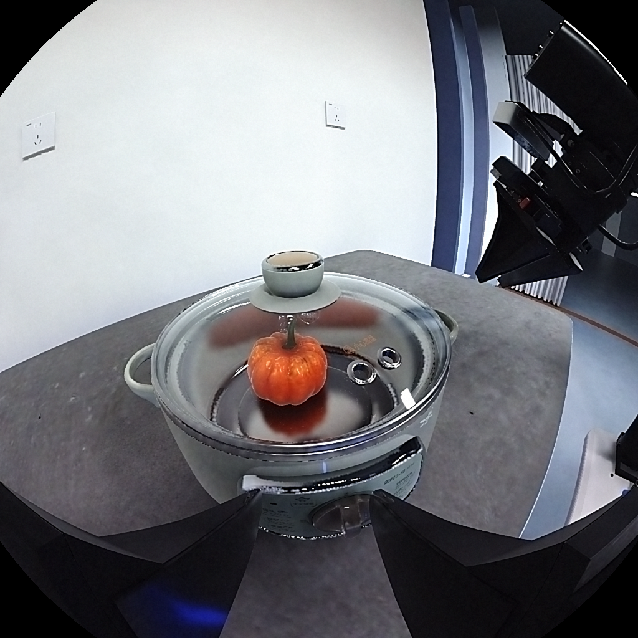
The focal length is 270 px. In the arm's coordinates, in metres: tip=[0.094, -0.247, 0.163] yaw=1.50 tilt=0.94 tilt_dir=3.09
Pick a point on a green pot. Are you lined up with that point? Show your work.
Green pot: pixel (322, 488)
Where the gripper would land if lowered straight down: (324, 565)
Offset right in the image: about 0.002 m
Offset up in the image: about 0.020 m
Image right, in the arm's axes = (cos(yaw), sin(yaw)) = (cos(1.50), sin(1.50)) = (0.071, 0.997)
Image up, in the arm's axes = (-sin(yaw), cos(yaw)) = (-0.997, 0.071)
Move = offset right * image right + offset up * image up = 0.002 * (0.071, 0.997) + 0.020 * (-0.997, 0.071) = (-0.020, 0.003) m
New position = tip + move = (0.094, -0.247) + (-0.020, 0.003) = (0.074, -0.244) m
Distance to move = sqrt((-0.020)^2 + 0.003^2) = 0.02022 m
Lined up (within 0.02 m)? 0.02022 >= 0.02, so no
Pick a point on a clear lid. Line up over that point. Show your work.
Clear lid: pixel (323, 382)
Where the gripper would land if lowered straight down: (324, 565)
Offset right in the image: about 0.003 m
Offset up in the image: about 0.063 m
Image right, in the arm's axes = (cos(yaw), sin(yaw)) = (cos(1.50), sin(1.50)) = (0.071, 0.997)
Image up, in the arm's axes = (-sin(yaw), cos(yaw)) = (-0.997, 0.071)
Move = offset right * image right + offset up * image up = 0.003 * (0.071, 0.997) + 0.063 * (-0.997, 0.071) = (-0.063, 0.007) m
New position = tip + move = (0.094, -0.247) + (-0.063, 0.007) = (0.031, -0.240) m
Distance to move = sqrt((-0.063)^2 + 0.007^2) = 0.063 m
Lined up already (within 0.02 m)? 0.063 >= 0.02, so no
